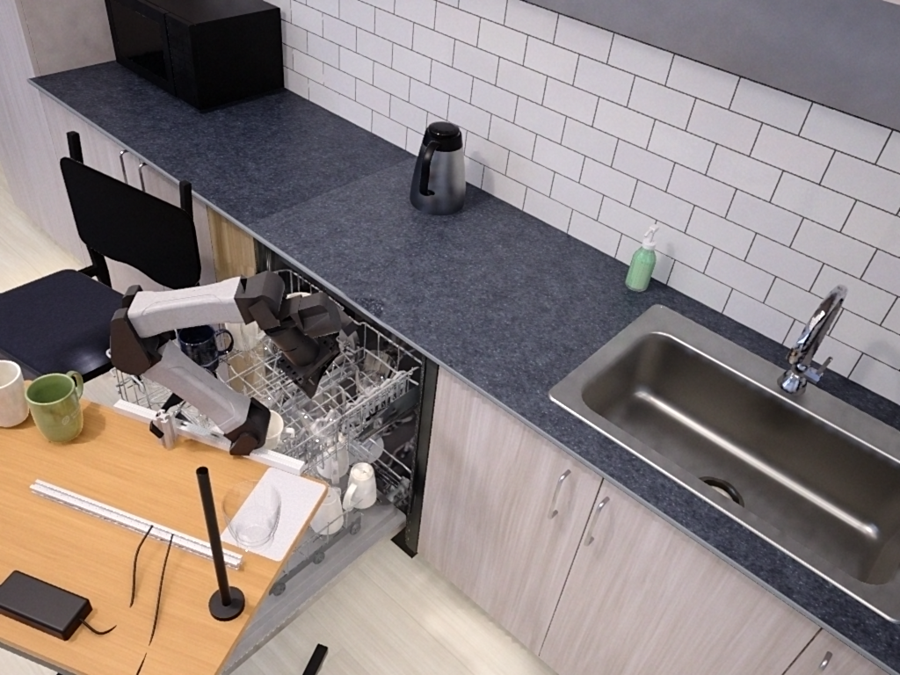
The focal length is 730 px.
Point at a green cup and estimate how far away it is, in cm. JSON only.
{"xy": [46, 402], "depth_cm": 138.9}
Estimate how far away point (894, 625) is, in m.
1.147
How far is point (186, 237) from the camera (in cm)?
184.4
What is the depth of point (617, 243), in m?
1.850
